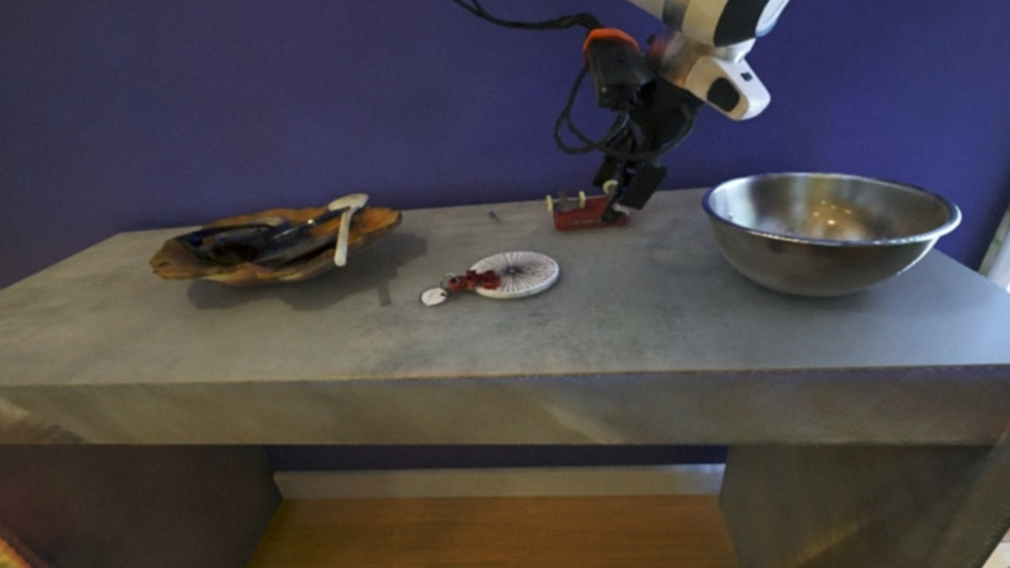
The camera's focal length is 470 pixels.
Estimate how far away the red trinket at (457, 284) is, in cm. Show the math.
Real span ~ 8.6 cm
Opposite edges: (419, 295), (495, 274)
Apparent span = sqrt((495 - 419)**2 + (295 - 274)**2) = 79 px
Depth = focal length * real span / apparent span = 470 * 8.6 / 79 = 51.2 cm
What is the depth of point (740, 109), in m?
0.442
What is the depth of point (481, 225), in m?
0.692
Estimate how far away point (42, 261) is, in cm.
91.9
